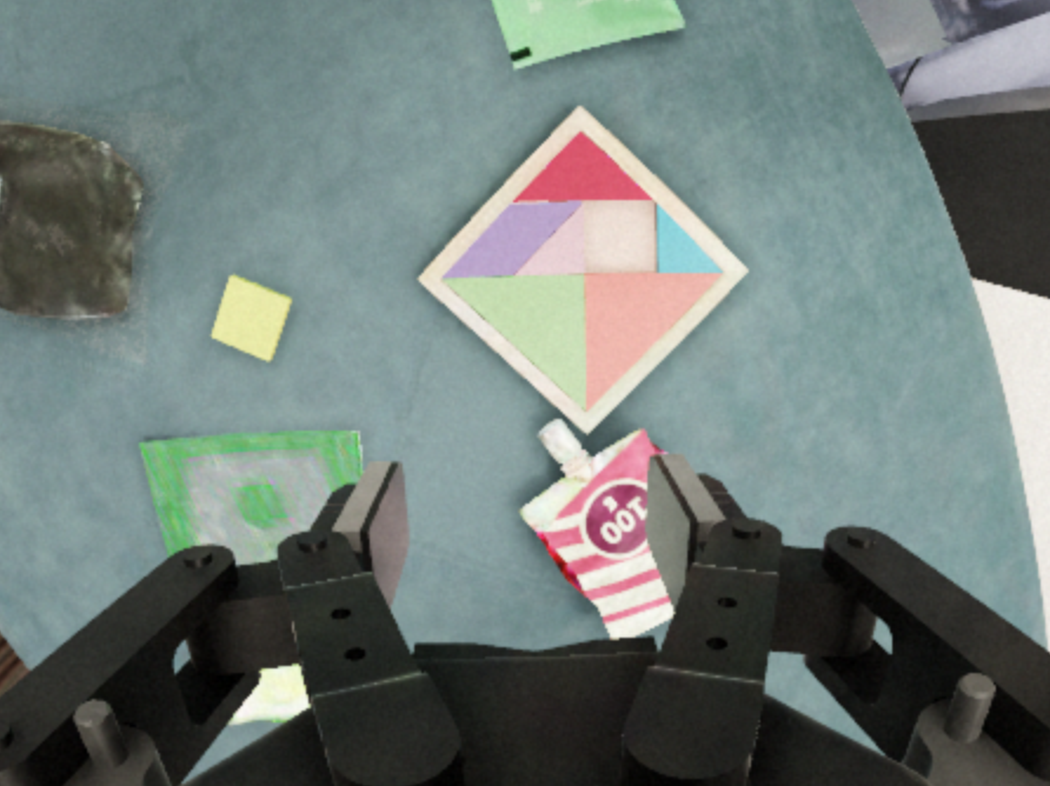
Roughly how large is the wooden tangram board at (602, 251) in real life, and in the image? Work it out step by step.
True size ≈ 11.8 cm
Endpoints: (501, 356), (666, 186)
Size in the image = √((666 - 501)² + (356 - 186)²) = 237 px
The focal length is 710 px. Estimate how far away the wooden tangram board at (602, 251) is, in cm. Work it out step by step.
Distance from the camera = focal length × true size / size in the image = 710 × 11.8 / 237 = 35.4 cm
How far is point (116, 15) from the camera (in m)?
0.309
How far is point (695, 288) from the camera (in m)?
0.347
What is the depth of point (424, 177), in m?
0.340
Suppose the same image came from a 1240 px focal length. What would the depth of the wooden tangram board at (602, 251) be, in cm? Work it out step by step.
Distance from the camera = focal length × true size / size in the image = 1240 × 11.8 / 237 = 61.7 cm
